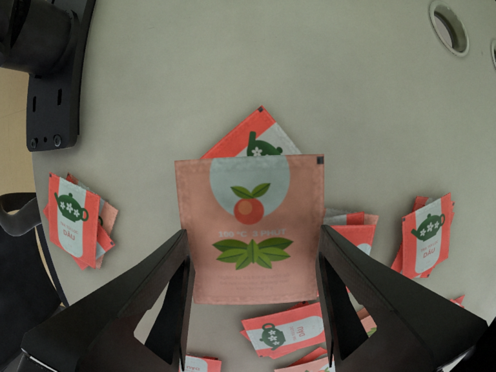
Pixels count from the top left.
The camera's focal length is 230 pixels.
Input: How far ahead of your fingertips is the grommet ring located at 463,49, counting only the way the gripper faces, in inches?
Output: 4.5in
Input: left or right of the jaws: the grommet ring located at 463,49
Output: right
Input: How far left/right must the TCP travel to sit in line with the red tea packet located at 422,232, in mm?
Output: right: 152mm
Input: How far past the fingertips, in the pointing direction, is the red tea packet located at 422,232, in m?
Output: 0.038m
